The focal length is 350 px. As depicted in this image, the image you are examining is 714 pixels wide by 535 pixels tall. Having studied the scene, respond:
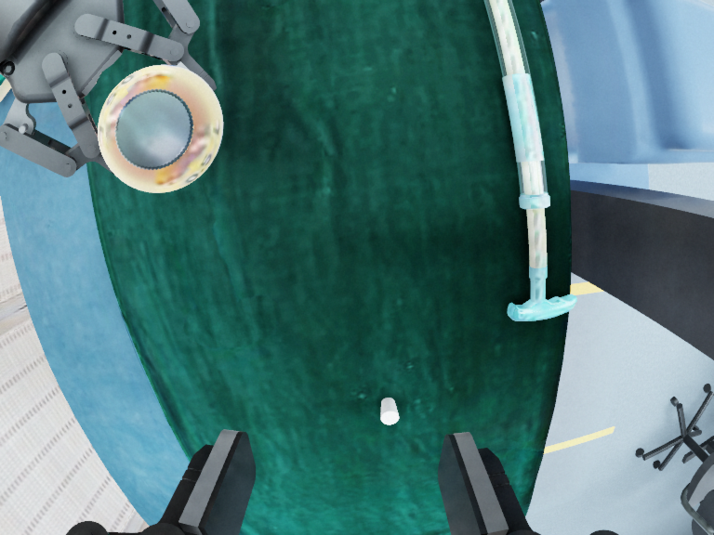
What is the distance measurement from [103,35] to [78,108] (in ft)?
0.137

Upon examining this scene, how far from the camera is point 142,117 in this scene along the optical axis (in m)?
0.095

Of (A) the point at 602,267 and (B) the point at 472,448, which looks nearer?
(B) the point at 472,448

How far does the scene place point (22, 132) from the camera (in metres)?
0.118

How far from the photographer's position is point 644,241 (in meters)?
0.325

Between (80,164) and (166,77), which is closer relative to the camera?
(166,77)

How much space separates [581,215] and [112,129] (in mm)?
574

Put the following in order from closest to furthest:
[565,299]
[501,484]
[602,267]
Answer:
[501,484] < [565,299] < [602,267]

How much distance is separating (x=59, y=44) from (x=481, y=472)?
256mm

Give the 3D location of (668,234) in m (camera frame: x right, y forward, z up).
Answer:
(0.350, 0.280, 0.037)

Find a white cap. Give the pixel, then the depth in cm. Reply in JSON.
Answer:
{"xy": [388, 404], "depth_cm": 35.0}

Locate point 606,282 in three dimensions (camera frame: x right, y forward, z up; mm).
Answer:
(363, 418, -22)

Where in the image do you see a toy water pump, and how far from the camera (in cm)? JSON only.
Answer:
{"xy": [527, 110], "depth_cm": 25.5}

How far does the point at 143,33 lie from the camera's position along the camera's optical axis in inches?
5.30

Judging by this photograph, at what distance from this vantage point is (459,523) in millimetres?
69

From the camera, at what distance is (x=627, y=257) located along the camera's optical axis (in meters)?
0.365

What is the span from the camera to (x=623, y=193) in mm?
400

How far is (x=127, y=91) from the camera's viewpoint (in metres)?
0.111

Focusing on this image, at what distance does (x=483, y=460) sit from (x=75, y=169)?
238mm
